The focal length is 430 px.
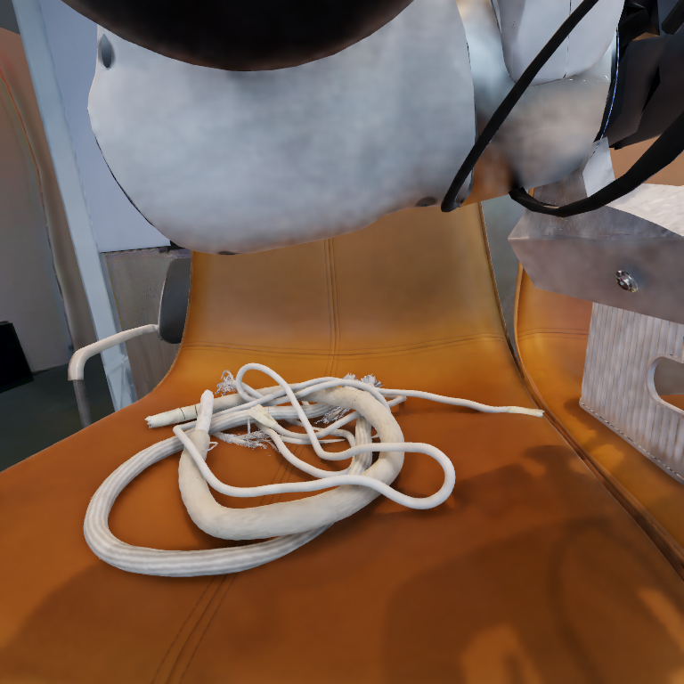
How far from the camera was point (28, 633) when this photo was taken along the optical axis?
214mm

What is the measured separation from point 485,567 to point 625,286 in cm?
14.5

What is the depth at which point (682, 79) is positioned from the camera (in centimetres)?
15.1

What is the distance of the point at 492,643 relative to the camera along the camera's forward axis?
0.572 ft

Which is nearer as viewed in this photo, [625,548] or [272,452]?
[625,548]

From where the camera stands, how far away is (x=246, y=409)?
432mm

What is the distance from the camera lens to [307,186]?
0.152m

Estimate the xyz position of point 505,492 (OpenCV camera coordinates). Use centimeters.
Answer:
(9.8, 9.0, 25.6)

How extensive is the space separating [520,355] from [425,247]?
0.168 m

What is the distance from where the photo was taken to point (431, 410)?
1.364 feet

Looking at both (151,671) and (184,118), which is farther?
(151,671)

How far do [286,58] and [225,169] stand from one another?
2.90 inches

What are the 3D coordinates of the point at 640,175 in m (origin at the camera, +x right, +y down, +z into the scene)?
(0.075, -0.042, 0.108)

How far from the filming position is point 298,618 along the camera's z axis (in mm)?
210

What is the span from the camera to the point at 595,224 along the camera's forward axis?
0.163m

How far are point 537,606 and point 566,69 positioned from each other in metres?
0.204

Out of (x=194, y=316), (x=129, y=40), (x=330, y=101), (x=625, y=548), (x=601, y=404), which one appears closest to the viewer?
(x=129, y=40)
